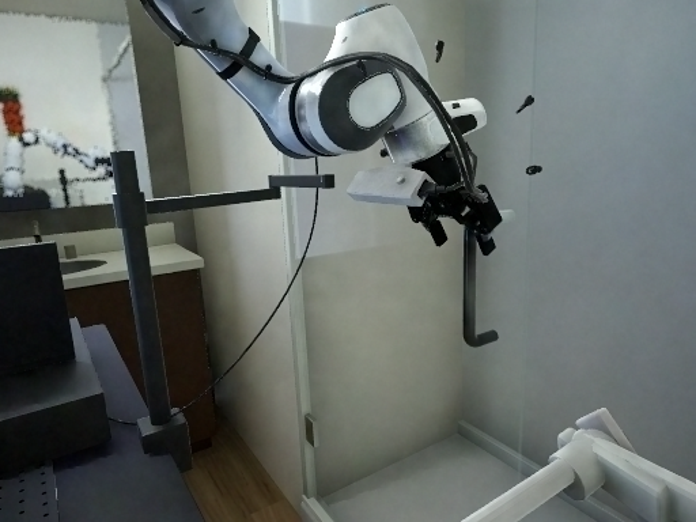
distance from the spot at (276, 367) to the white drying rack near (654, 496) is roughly 56.7 inches
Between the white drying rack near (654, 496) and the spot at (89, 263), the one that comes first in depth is the white drying rack near (654, 496).
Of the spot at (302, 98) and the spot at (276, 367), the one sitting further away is the spot at (276, 367).
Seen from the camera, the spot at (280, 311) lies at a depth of 57.6 inches.
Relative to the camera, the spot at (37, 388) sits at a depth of 30.6 inches.
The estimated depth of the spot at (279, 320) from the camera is 58.3 inches.
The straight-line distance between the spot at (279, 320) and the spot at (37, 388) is 30.2 inches.
